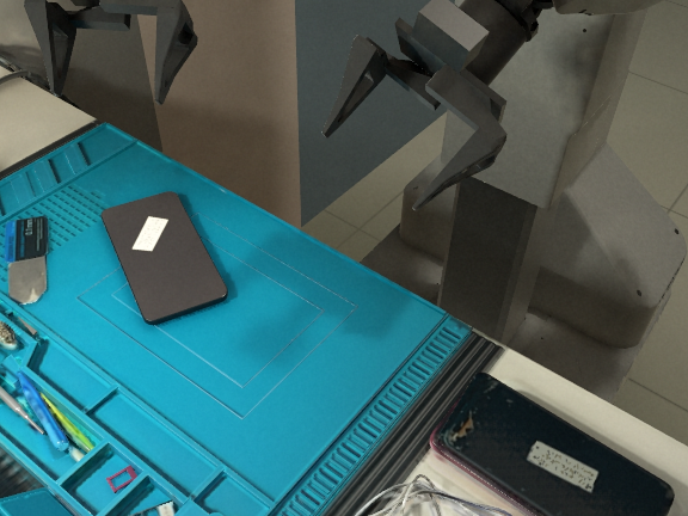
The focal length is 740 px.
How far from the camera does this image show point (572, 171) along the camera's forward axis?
974 mm

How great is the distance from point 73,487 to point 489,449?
297 mm

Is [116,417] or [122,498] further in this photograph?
[116,417]

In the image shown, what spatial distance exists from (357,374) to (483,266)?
54.9 centimetres

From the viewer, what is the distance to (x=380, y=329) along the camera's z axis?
0.637 meters

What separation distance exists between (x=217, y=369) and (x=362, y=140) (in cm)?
129.7

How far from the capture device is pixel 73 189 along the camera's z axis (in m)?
0.757

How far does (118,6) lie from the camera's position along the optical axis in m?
0.646

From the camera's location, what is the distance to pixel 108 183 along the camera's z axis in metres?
0.765

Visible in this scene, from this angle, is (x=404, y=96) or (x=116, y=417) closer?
(x=116, y=417)

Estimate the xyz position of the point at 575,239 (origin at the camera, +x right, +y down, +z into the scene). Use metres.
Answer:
(0.375, -0.030, 1.198)

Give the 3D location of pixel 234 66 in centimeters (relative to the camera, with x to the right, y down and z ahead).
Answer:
(-19.6, -34.3, 133.7)

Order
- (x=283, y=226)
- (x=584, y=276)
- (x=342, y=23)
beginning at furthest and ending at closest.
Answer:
(x=342, y=23)
(x=584, y=276)
(x=283, y=226)

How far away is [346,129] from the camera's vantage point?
1751 millimetres

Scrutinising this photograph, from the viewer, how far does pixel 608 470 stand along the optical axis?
20.86 inches

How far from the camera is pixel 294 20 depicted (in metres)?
1.411

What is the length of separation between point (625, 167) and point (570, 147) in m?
0.428
